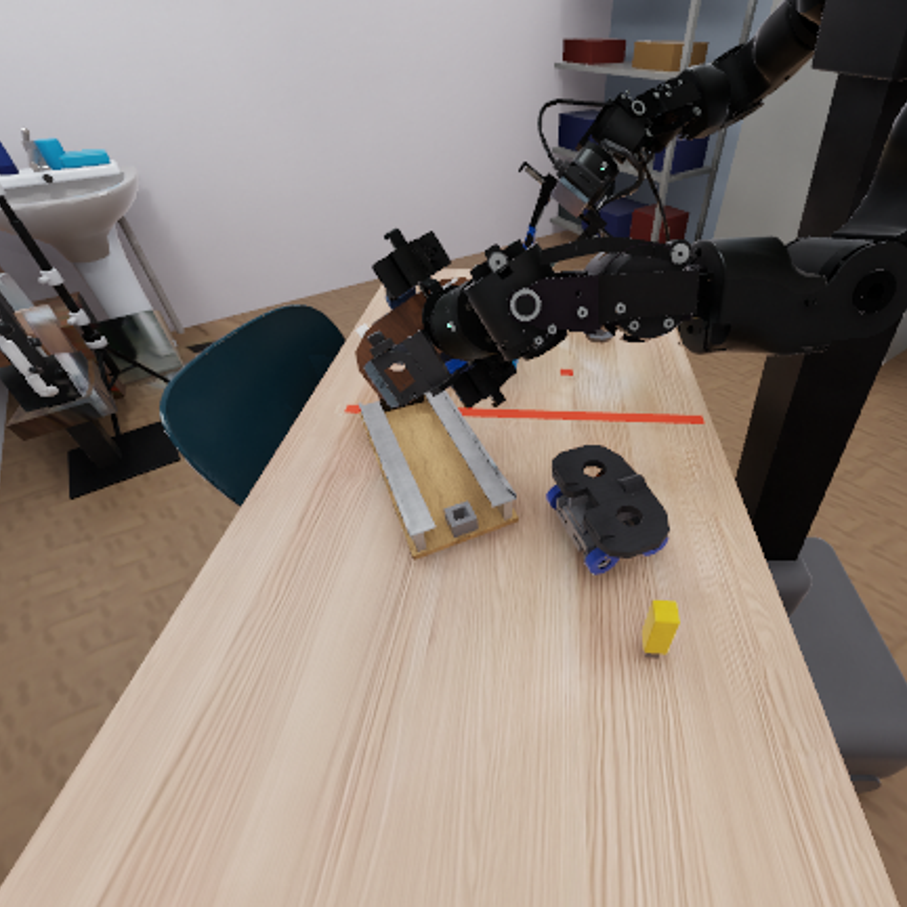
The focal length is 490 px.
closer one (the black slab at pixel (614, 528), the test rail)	black slab
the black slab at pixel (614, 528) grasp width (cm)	9.5
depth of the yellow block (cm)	40.0
